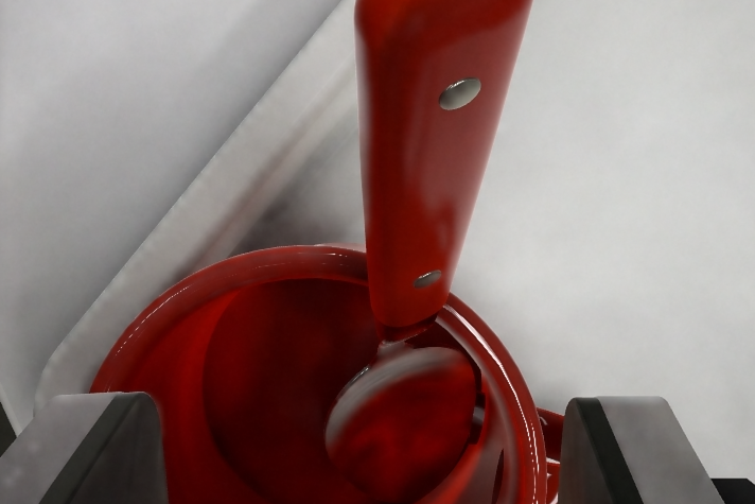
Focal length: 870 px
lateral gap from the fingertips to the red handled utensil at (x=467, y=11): 0.9 centimeters to the right.
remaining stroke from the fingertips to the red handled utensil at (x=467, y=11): 2.2 centimeters.
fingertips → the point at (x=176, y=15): 19.9 centimeters.
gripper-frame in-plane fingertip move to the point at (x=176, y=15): 6.1 centimeters to the left and 2.3 centimeters up.
